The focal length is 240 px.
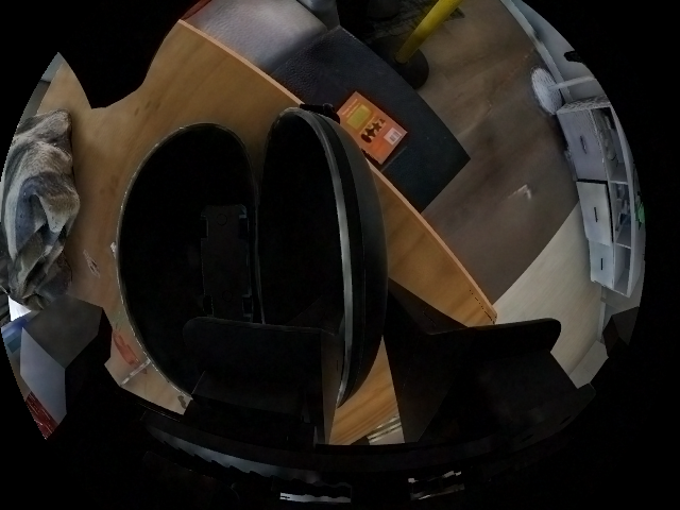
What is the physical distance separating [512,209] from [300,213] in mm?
1518

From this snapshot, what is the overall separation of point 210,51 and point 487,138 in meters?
1.407

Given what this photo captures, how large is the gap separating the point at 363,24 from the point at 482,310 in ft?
4.138

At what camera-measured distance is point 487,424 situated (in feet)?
0.100

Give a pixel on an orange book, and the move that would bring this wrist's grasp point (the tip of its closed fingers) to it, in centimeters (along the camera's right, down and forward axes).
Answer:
[369, 121], offset (7.1, -38.7, 48.2)

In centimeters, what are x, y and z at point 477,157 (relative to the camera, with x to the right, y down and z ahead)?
(74.1, -52.4, 107.0)

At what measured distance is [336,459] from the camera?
0.087 ft

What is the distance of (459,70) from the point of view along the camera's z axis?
93.1 cm

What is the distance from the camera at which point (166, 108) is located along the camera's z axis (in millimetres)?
104

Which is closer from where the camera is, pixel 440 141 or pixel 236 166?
pixel 236 166

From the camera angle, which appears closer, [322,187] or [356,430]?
[322,187]

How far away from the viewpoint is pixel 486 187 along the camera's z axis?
1118mm

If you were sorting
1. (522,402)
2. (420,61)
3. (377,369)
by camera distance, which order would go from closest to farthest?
(522,402) < (377,369) < (420,61)

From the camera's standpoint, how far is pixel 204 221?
110mm

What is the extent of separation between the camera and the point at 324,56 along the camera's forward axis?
53.3 centimetres

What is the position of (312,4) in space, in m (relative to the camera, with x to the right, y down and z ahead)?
(-0.089, -0.818, 0.472)

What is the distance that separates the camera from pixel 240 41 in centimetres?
47.6

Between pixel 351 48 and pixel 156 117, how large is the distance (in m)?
0.699
